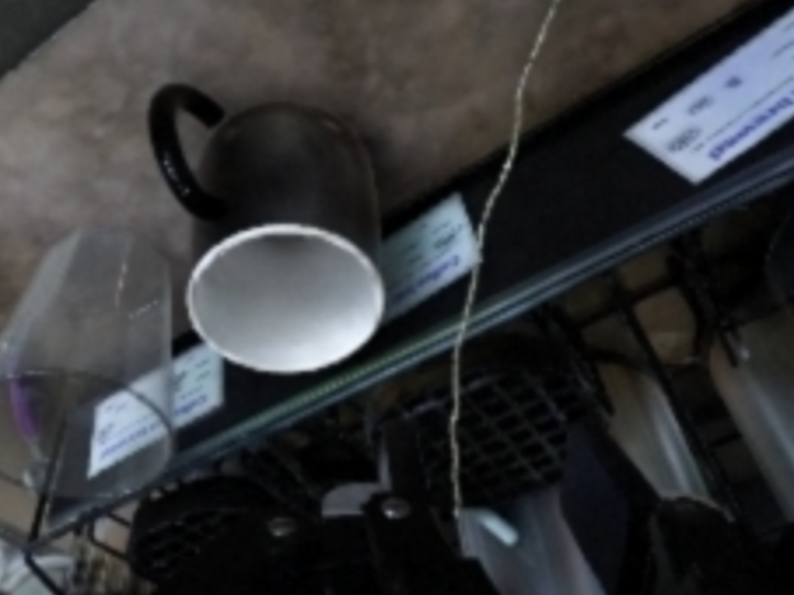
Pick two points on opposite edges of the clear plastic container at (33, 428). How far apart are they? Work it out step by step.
Real size ≈ 12.9 cm
Opposite edges: (66, 238), (66, 497)
Size in pixels = 497 - 238 = 259 px
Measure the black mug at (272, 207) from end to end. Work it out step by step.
Real size ≈ 12.2 cm
Opposite edges: (249, 105), (310, 370)
Size in pixels = √((310 - 249)² + (370 - 105)²) = 272 px
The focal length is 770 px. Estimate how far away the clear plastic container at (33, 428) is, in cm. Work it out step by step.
Depth = focal length · real size / size in pixels = 770 · 12.9 / 259 = 38.4 cm
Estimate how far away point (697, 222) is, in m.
0.28
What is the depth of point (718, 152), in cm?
29.3
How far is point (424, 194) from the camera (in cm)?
39.3
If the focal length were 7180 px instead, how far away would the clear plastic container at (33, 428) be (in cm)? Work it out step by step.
Depth = focal length · real size / size in pixels = 7180 · 12.9 / 259 = 357.6 cm
